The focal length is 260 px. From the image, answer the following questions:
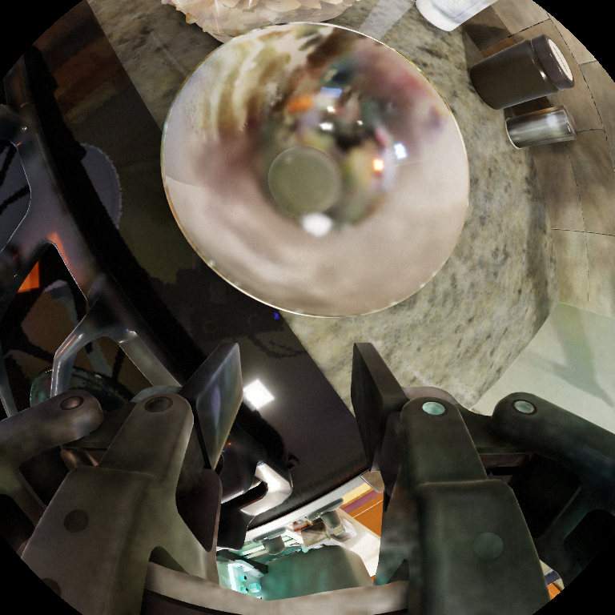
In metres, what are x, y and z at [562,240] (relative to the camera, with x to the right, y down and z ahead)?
(0.294, -0.077, 0.193)

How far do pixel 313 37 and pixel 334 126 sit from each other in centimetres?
5.5

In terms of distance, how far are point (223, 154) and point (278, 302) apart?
0.076m

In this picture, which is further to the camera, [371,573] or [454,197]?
[371,573]

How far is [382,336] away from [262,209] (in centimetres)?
10.8

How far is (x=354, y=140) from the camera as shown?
123 millimetres

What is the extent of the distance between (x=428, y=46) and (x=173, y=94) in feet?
0.661

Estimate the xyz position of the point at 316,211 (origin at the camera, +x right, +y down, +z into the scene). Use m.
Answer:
(0.005, -0.052, 0.136)

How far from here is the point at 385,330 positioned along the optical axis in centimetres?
16.7

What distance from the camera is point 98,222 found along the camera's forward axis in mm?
105

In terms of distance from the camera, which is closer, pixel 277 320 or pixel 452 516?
pixel 452 516

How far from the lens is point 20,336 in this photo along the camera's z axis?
101 millimetres

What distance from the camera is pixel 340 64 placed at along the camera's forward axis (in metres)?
0.085

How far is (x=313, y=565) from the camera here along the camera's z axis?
0.359 meters

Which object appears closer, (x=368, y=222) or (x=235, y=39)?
(x=235, y=39)

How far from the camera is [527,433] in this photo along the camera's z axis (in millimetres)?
29

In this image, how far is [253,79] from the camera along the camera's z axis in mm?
84
